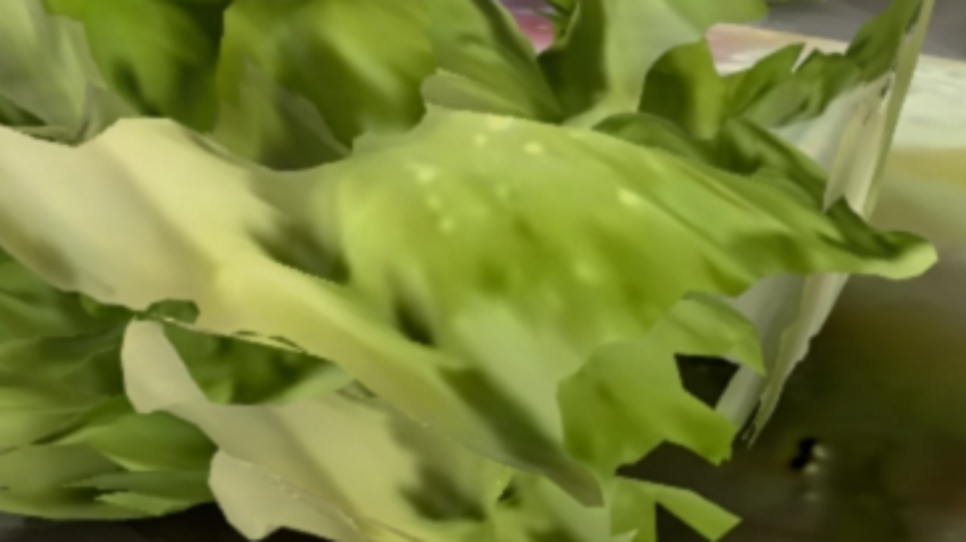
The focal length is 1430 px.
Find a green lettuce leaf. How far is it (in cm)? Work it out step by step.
Position in the image: (606, 67)
Opposite edges: (560, 108), (920, 51)
Span in the image = √((920 - 560)² + (108 - 51)²) = 364 px
Physical span ≈ 6.5 cm
Distance from the camera = focal length · physical span / span in the image = 1430 · 6.5 / 364 = 25.5 cm
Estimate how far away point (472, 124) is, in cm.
17.8
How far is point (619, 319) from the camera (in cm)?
16.8
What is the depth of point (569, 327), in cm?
16.7
